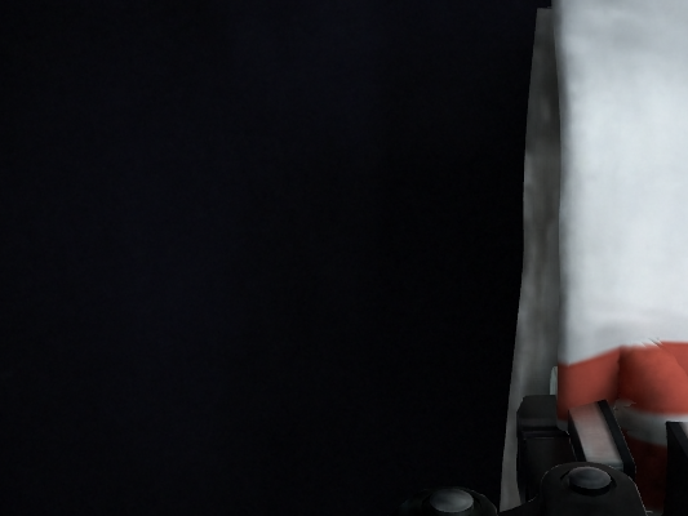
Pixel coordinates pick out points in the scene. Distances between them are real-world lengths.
dist the point at (132, 462) to the point at (457, 179) - 9.0 centimeters
depth reading for the point at (567, 332) - 14.3 centimeters
camera depth of the point at (132, 462) - 17.7 centimeters
the point at (457, 179) z-depth - 20.6 centimeters
